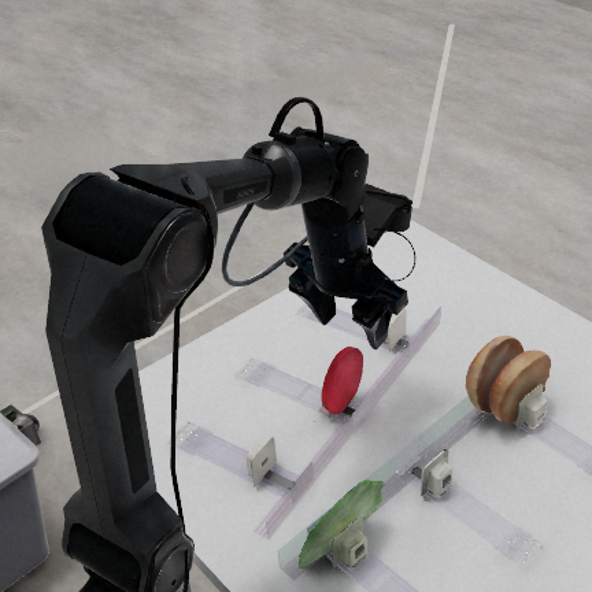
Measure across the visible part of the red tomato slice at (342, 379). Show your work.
Real span ≈ 7.9 cm
Endpoints: (331, 412), (353, 347)
Span in pixels = √((353 - 331)² + (412 - 347)²) = 69 px
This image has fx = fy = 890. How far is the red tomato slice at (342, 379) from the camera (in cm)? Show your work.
Distance from the camera = focal length × real span / span in pixels = 890 × 7.9 / 69 = 101.9 cm
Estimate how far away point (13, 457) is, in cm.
160.5
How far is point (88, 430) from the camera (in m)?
0.627
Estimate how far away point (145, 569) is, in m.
0.691
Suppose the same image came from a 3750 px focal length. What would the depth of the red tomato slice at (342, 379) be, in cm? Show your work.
Distance from the camera = focal length × real span / span in pixels = 3750 × 7.9 / 69 = 429.3 cm
